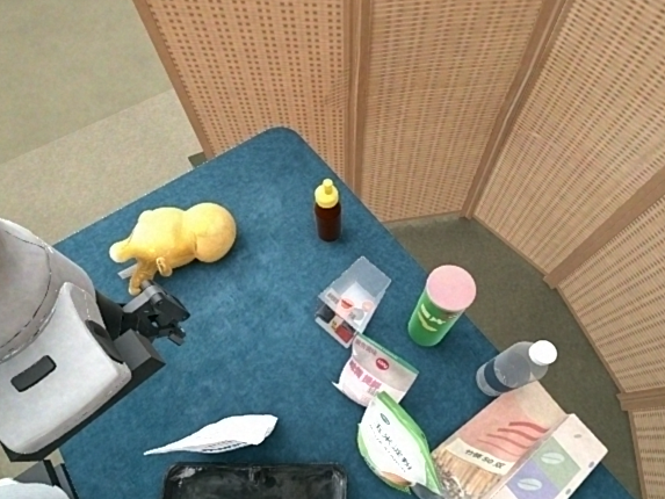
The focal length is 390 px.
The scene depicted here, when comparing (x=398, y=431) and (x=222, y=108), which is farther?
(x=222, y=108)

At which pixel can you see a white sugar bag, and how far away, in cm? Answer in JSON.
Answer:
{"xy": [247, 433], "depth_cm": 50.4}

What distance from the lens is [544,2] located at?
3.124ft

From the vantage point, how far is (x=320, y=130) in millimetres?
1207

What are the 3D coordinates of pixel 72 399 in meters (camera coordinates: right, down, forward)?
(-0.144, 0.084, 0.222)

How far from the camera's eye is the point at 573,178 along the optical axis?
1.188 meters

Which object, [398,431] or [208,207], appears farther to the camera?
[208,207]

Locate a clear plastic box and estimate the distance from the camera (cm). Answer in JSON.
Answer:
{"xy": [344, 305], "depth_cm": 67.4}

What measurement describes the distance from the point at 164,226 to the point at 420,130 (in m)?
0.858

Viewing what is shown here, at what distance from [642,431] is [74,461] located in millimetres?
1591

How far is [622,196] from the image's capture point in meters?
1.094

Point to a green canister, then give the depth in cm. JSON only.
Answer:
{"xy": [428, 333], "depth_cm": 64.2}

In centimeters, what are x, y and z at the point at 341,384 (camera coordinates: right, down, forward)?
(1.8, 23.6, 65.9)

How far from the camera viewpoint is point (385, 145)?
128.6 cm

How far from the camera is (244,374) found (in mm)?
699

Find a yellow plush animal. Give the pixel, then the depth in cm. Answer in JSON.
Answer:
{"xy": [185, 238], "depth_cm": 75.4}

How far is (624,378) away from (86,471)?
5.176ft

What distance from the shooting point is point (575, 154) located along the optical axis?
1.141 metres

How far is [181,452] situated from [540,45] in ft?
4.120

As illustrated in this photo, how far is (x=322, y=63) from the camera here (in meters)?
1.012

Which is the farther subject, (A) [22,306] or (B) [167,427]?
(B) [167,427]
